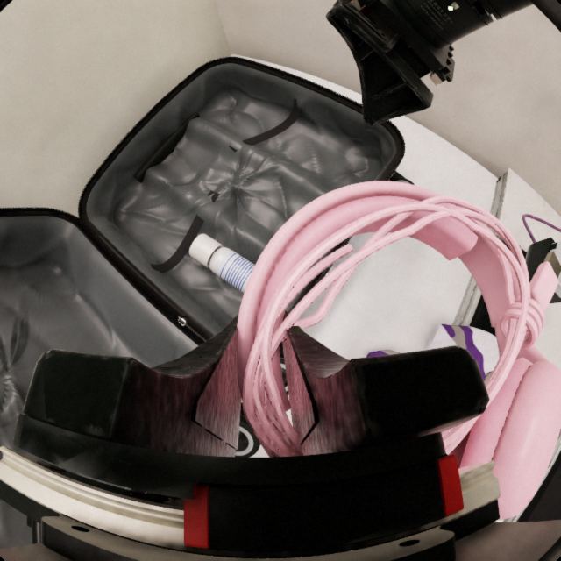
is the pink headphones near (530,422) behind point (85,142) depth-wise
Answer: Nope
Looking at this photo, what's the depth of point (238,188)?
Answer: About 0.420 m
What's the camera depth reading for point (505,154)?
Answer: About 0.394 m
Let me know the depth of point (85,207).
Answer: About 0.354 m
